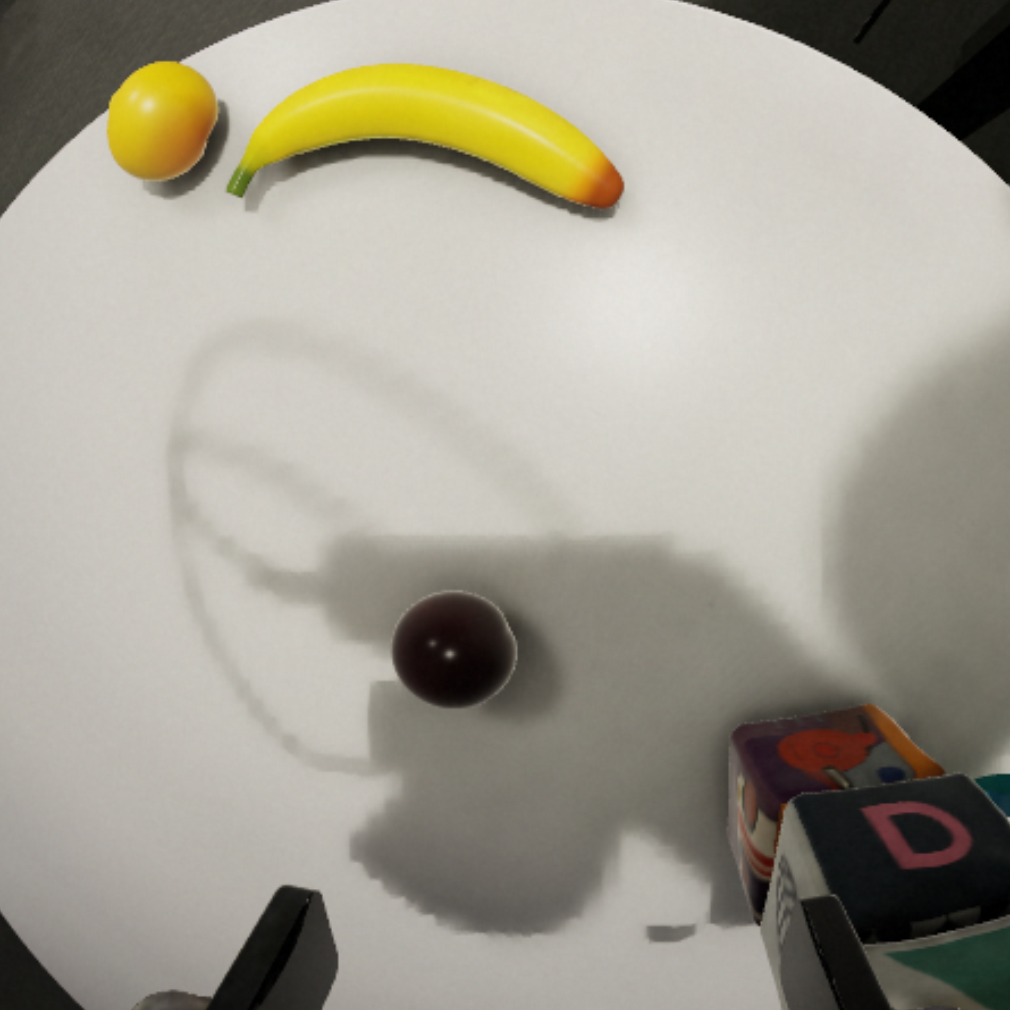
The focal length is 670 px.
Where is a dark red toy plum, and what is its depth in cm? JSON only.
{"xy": [452, 657], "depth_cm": 25.0}
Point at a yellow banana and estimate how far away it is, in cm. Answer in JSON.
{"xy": [407, 105], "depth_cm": 25.2}
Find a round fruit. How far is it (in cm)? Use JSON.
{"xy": [155, 146], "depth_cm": 24.5}
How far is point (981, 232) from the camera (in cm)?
28.2
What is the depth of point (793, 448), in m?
0.292
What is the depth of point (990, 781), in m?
0.211
